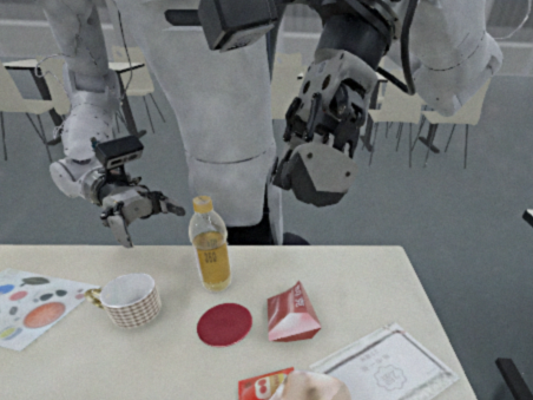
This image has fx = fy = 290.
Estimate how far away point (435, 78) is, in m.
0.430
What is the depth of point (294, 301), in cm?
48.5
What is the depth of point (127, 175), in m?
0.578
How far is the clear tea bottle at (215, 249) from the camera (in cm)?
48.3
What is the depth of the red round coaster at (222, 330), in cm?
48.2
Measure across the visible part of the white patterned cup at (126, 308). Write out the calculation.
Physical span: about 9.2 cm
Opposite edges: (114, 278), (135, 327)
Span in the image = sqrt((135 - 114)^2 + (327 - 278)^2) = 53 px
